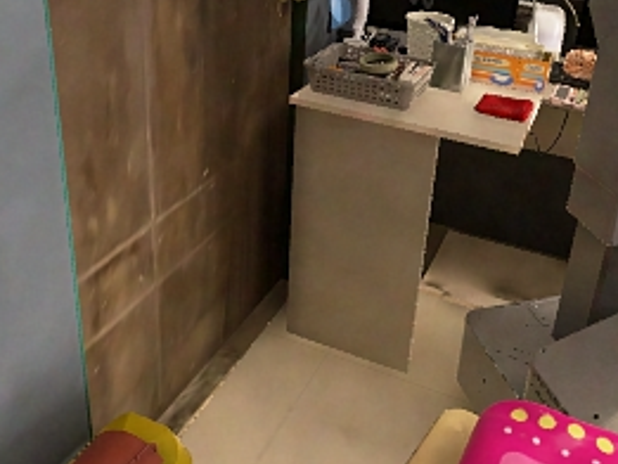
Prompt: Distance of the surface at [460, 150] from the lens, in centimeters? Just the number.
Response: 237

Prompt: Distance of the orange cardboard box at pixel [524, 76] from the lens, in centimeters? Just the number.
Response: 171

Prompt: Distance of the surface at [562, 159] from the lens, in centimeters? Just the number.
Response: 222

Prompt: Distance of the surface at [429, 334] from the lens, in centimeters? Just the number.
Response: 204

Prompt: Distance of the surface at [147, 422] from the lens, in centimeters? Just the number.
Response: 134

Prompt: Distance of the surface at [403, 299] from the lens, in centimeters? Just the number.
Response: 179

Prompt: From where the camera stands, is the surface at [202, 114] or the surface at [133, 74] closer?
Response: surface at [133, 74]

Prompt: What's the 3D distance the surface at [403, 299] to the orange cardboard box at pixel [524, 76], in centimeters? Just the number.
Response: 67

